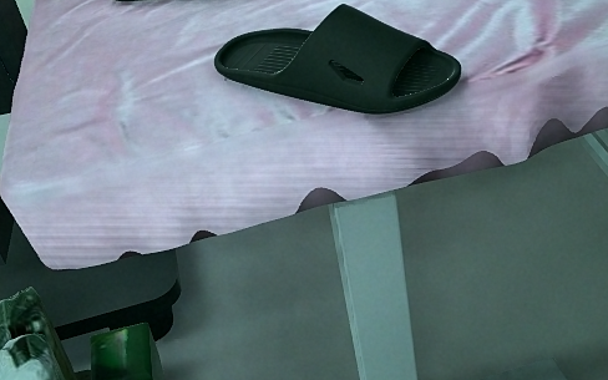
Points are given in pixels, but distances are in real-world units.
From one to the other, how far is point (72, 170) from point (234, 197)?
0.532ft

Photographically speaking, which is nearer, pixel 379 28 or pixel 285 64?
pixel 379 28

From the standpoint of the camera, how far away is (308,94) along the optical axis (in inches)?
31.80

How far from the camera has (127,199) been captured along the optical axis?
79.2cm

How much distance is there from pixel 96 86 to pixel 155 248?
213 mm

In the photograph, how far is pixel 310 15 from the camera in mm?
973

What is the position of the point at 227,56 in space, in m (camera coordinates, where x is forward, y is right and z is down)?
(0.901, -0.087, -0.151)

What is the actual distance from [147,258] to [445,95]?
889 mm

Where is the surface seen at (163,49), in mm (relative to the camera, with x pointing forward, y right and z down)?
(965, -170, -170)

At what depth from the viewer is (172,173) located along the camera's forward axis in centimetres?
78.1

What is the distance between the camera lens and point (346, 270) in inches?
40.75

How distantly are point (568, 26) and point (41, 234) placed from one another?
59.3 cm

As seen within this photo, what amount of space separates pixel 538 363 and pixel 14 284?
0.970 metres

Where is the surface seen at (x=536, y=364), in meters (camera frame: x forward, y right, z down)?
(1.333, 0.386, 0.290)

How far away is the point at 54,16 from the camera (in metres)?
1.094

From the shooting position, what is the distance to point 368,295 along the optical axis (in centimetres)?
107.0

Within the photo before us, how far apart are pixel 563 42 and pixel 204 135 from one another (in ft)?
1.262

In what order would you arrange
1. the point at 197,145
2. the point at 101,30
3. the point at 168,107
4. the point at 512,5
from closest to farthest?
the point at 197,145
the point at 168,107
the point at 512,5
the point at 101,30

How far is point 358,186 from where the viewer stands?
0.847 meters

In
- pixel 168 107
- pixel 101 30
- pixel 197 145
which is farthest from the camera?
pixel 101 30

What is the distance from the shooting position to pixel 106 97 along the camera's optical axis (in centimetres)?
89.3

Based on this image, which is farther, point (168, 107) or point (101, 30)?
point (101, 30)

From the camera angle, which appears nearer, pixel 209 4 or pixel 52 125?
pixel 52 125
